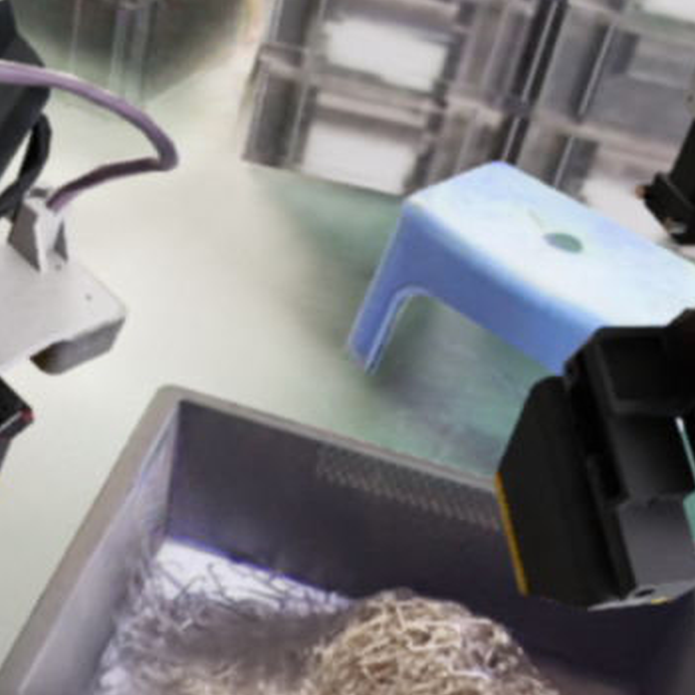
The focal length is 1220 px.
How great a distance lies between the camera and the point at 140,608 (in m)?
0.686

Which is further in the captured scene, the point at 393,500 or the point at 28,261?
the point at 393,500

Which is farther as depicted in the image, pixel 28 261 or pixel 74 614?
pixel 74 614

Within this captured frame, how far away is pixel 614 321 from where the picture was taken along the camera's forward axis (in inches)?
31.76

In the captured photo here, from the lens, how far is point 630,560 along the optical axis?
29.0 centimetres

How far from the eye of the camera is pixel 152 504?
0.678 m

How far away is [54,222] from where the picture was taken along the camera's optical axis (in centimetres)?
50.9

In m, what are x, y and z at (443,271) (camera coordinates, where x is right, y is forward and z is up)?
(0.069, 0.875, 0.054)

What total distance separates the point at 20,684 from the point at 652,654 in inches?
14.86

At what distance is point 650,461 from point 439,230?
584mm

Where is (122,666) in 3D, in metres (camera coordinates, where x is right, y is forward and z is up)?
(-0.120, 0.651, -0.171)

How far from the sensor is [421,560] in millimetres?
709

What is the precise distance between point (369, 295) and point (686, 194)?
1.928ft

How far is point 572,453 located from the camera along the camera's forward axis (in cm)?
31.1

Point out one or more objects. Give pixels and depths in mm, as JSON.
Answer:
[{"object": "white sheet", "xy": [245, 650], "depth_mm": 681}, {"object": "dark grey bin", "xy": [401, 532], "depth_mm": 702}, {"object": "blue low stool", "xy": [568, 269], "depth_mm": 849}]

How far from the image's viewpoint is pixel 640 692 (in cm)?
71.6

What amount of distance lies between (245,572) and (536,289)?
0.278 metres
